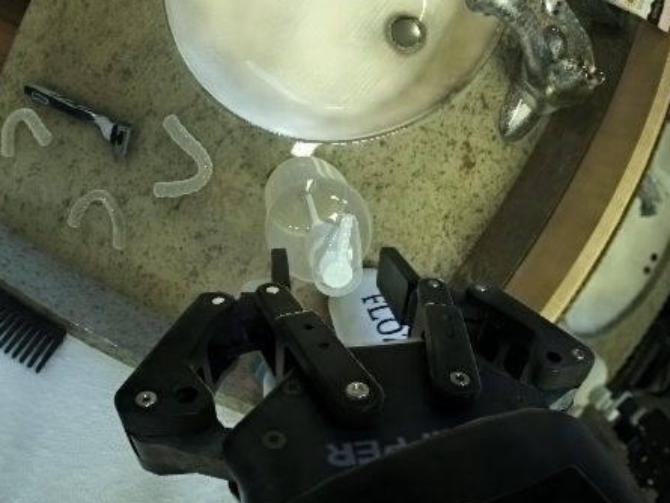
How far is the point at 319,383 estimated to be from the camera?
81mm

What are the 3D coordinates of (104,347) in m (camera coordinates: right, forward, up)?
(-0.210, 0.281, -0.092)

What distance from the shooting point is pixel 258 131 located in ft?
1.015

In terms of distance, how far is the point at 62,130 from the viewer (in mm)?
268

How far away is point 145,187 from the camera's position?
0.308 m

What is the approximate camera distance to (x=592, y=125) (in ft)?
0.955

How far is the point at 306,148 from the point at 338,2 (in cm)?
23.6

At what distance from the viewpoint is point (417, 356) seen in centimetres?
10.0

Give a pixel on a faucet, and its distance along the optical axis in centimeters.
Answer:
(568, 70), 25.6 centimeters

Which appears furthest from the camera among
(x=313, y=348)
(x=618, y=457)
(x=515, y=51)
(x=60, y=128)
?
(x=515, y=51)

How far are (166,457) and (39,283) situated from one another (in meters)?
0.316

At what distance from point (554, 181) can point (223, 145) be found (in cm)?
32.6

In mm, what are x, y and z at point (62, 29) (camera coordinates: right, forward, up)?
(-254, 229, 213)

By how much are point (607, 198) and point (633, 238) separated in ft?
0.140

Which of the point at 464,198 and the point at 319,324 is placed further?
the point at 464,198

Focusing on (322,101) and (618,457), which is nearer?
(618,457)

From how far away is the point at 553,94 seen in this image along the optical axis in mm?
290

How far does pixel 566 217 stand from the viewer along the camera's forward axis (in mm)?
290

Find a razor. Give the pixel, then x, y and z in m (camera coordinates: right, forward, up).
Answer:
[54,101], at (-0.256, 0.244, 0.139)
